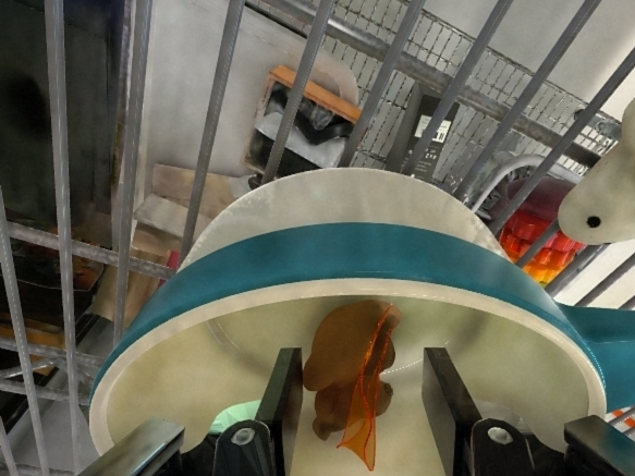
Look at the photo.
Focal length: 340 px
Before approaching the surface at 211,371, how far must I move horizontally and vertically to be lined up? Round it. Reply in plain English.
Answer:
Roughly 6 centimeters to the left and 1 centimeter down.
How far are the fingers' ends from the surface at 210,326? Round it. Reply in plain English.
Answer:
It measures 6 centimeters.
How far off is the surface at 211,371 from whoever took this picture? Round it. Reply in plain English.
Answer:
Its depth is about 13 centimeters.
